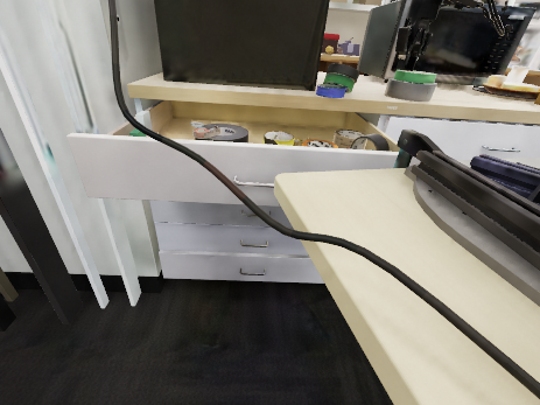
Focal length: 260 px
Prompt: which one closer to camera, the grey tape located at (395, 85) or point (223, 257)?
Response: For the grey tape located at (395, 85) versus point (223, 257), closer to the camera is the grey tape located at (395, 85).

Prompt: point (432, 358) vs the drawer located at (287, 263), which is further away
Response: Between point (432, 358) and the drawer located at (287, 263), the greater distance from the camera belongs to the drawer located at (287, 263).

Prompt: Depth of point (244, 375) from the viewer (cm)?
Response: The z-distance from the camera to point (244, 375) is 91.4 cm.

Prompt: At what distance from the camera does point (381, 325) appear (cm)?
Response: From the look of it, point (381, 325) is 13.8 cm from the camera.

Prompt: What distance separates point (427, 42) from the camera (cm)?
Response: Relative to the camera, point (427, 42) sits at a depth of 77.8 cm.

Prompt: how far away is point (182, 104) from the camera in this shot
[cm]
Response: From where the picture was taken, point (182, 104) is about 97.3 cm away.

